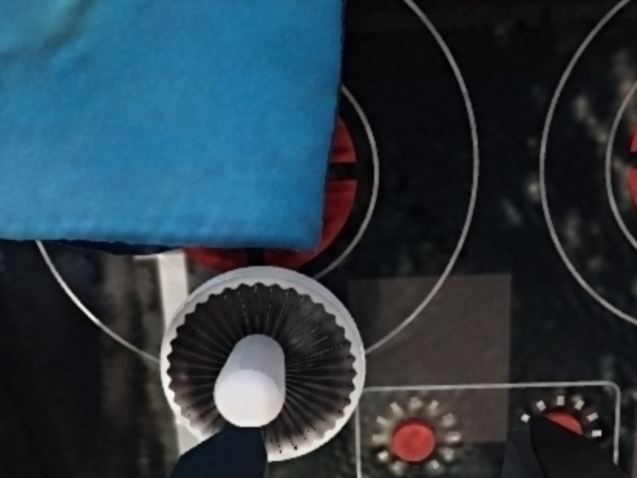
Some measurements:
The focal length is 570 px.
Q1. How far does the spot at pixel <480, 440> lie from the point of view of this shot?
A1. 15.1 centimetres.

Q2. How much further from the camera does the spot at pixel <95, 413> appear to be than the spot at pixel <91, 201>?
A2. 2.4 centimetres.

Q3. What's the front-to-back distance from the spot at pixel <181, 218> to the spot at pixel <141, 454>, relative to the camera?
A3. 2.5 centimetres.

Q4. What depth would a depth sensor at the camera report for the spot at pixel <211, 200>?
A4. 12.8 centimetres.

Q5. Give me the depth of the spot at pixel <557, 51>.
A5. 12.5 centimetres.

